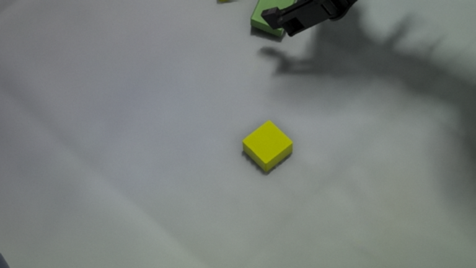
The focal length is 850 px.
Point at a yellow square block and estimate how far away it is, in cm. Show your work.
Location: (271, 142)
Edge pixels: (253, 131), (281, 159)
Span in pixels = sqrt((281 - 253)^2 + (159 - 131)^2) = 40 px
Actual span ≈ 3.3 cm
Distance from the camera = focal length * actual span / span in pixels = 850 * 3.3 / 40 = 70.1 cm
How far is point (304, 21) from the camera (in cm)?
70.2
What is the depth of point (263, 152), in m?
0.694
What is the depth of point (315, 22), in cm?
70.2
